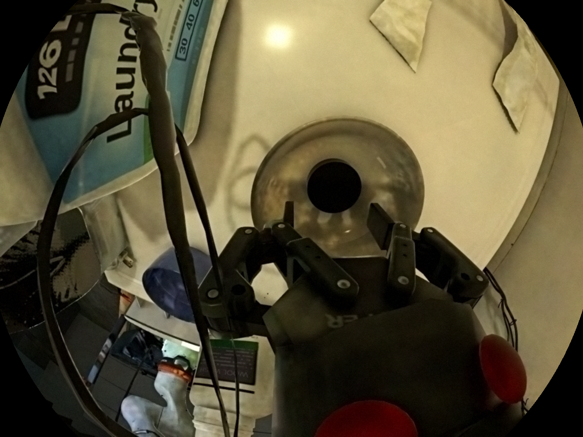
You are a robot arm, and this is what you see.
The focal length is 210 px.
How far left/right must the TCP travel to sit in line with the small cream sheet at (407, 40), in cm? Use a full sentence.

The TCP must translate sideways to align with the small cream sheet at (407, 40), by 6.8 cm right.

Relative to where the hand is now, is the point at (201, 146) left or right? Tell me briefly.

Measured against the claw, the point at (201, 146) lies left.

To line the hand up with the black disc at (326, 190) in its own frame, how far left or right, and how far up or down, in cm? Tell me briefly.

The gripper should go 0.2 cm left and 1.0 cm up.

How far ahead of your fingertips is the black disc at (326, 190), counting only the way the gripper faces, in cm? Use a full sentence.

Along the tool axis, the black disc at (326, 190) sits beyond the tool tip by 1.8 cm.

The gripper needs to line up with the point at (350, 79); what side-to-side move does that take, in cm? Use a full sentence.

Seen from the wrist camera, the point at (350, 79) is offset from the fingertips by 1.7 cm right.

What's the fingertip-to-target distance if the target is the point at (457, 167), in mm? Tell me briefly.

The point at (457, 167) sits 162 mm from the gripper's fingertips.

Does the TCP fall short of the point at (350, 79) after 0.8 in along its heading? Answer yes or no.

yes

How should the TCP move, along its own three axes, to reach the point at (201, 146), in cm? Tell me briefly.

Move 12.0 cm left, 5.0 cm up and 3.7 cm forward.

